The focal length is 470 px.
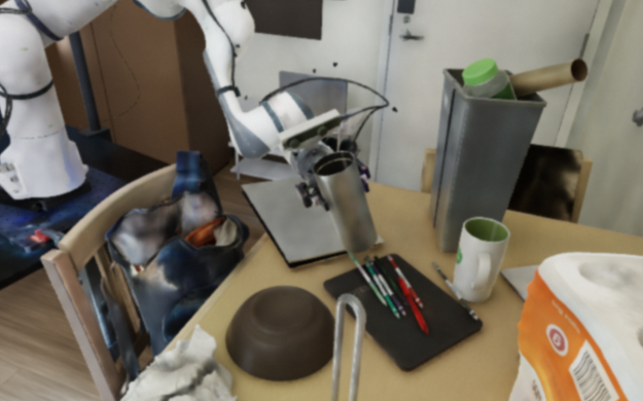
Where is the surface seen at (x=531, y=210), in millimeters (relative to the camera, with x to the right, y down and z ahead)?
(600, 28, 1345)

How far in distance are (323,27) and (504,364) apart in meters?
2.172

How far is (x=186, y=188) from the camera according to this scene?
42.57 inches

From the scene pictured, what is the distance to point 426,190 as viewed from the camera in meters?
1.324

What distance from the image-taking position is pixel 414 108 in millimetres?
2588

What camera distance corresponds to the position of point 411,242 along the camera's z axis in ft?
3.557

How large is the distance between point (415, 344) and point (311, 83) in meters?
1.956

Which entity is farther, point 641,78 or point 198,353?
point 641,78

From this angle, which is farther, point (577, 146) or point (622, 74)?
point (577, 146)

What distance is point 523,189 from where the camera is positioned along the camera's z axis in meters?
1.332

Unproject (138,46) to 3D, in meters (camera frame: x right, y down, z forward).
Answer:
(-0.923, -0.775, 2.386)

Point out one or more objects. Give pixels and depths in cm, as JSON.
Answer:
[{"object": "bowl", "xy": [300, 331], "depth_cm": 76.3}, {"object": "steel tumbler", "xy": [348, 203], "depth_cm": 85.6}, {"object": "grey bin", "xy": [460, 187], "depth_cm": 95.7}, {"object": "white mug", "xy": [475, 263], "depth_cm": 86.6}]

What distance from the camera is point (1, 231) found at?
3.373 ft

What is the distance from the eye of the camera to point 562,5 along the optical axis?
212.1 centimetres

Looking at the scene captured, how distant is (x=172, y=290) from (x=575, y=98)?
2149 millimetres

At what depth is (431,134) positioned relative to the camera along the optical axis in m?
2.621

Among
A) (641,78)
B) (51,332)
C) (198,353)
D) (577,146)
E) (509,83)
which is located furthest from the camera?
(577,146)

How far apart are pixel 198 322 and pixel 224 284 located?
0.361ft
